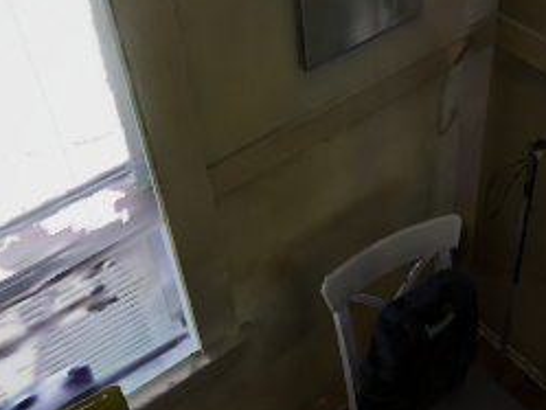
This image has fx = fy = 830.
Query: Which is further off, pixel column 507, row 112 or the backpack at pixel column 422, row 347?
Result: That would be pixel column 507, row 112.
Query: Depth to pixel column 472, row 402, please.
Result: Somewhere near 2.20 m.
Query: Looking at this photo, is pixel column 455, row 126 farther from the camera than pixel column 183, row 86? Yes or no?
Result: yes
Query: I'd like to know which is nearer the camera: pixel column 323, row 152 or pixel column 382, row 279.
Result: Pixel column 323, row 152, it seems.
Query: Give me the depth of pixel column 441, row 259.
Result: Around 2.17 m.
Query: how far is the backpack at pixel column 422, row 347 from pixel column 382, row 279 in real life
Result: 0.58 m or so.
